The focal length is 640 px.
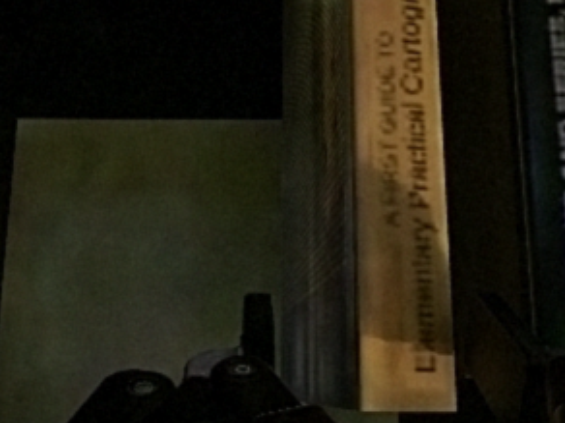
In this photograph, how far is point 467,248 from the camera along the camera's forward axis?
0.773 ft

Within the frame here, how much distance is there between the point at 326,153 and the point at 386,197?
0.051 meters

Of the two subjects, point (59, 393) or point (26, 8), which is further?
point (59, 393)

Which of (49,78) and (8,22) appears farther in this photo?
(49,78)

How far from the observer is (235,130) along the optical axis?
599mm

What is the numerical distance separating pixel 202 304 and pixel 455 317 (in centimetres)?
34.0

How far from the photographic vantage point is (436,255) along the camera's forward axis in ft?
0.592

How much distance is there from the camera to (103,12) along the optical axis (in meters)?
0.418

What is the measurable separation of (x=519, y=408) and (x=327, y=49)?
14.5cm

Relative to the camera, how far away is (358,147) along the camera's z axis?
0.187 metres

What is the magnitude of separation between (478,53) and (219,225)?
0.372 meters

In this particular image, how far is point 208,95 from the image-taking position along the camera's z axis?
534 mm

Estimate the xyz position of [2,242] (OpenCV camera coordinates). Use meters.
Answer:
(-0.240, 0.027, 0.538)

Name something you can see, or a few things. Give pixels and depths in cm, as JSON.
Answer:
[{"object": "tan book", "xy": [341, 240], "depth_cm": 19.8}]

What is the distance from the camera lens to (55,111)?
0.561m

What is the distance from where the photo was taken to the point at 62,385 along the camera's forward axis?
533mm

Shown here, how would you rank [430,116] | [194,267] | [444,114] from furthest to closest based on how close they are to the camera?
[194,267] → [444,114] → [430,116]

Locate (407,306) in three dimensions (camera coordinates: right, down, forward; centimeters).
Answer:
(3.4, 2.6, 17.5)
